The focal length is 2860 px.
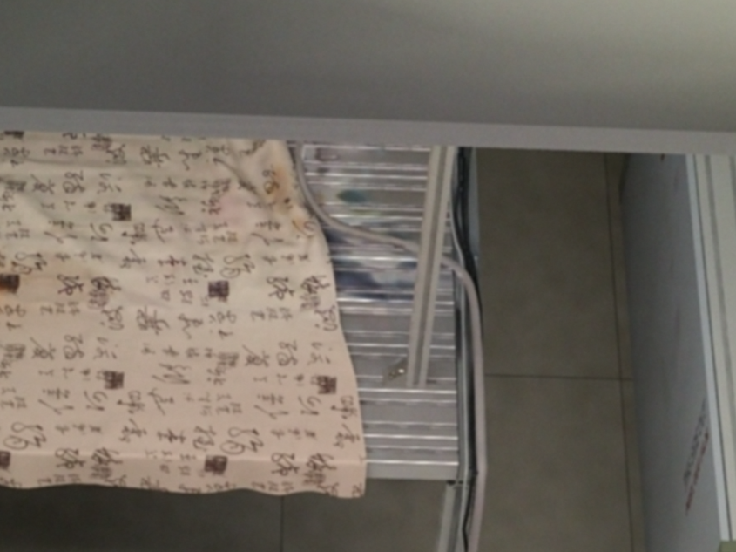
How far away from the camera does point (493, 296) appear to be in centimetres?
521.2

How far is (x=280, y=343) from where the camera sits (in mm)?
4189

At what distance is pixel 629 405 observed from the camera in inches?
200.03

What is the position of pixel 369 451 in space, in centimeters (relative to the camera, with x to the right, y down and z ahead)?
(0.2, 25.1, 409.9)

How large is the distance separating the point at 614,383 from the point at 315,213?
0.984m

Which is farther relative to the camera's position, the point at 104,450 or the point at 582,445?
the point at 582,445

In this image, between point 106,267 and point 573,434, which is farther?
point 573,434

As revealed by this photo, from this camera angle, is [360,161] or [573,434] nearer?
[360,161]

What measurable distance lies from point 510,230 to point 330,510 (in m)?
0.709

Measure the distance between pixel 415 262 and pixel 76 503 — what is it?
91.7 cm

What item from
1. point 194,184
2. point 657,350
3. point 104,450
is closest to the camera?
point 104,450

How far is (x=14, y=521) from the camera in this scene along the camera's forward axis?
4860mm

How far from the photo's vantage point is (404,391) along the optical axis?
13.626 ft

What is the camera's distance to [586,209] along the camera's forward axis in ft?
17.547

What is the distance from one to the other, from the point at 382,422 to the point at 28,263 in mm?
590

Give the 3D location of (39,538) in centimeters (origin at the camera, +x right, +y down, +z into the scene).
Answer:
(-55.5, 44.3, 484.3)

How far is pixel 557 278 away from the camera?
5.245 meters

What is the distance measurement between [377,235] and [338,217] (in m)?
0.075

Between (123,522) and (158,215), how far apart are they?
761 millimetres

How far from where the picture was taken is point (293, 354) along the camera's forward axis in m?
4.177

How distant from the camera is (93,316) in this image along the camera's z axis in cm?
419.7

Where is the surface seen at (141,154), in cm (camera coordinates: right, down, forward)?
(-34.8, -18.6, 439.2)

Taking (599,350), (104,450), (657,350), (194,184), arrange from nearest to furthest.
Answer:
(104,450)
(194,184)
(657,350)
(599,350)
